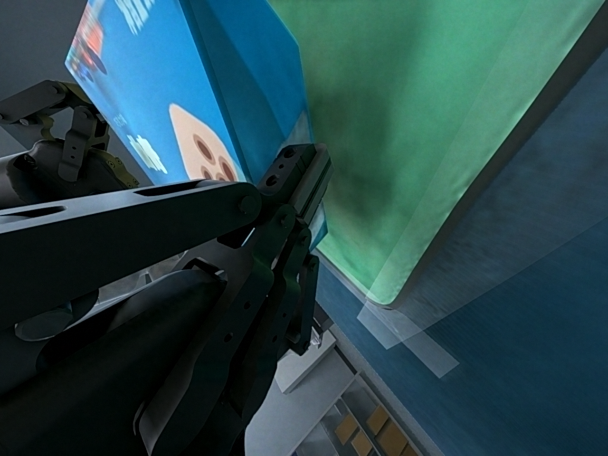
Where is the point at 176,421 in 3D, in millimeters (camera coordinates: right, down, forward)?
(-27, 41, 38)

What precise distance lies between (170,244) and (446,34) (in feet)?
0.379

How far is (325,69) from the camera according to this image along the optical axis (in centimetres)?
11.4

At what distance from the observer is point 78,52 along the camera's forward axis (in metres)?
0.100

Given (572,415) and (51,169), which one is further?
(51,169)

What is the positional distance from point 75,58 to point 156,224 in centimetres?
16.3

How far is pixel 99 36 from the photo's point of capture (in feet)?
0.257

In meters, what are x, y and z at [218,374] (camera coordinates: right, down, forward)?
(-0.022, 0.038, 0.046)

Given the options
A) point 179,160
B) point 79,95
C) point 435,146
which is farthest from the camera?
point 79,95

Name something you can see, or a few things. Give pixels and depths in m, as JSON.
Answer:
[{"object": "blue cloth", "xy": [392, 321], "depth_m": 0.192}]

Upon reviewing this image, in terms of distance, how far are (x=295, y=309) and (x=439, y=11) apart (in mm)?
137

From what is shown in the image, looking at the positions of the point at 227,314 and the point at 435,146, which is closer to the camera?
the point at 227,314

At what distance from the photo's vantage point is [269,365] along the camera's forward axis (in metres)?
0.064

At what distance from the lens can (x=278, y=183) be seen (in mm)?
70

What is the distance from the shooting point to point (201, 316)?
0.047m

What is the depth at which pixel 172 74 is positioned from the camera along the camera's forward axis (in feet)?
0.217

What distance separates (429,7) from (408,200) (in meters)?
0.081

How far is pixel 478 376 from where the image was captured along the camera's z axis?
0.136m
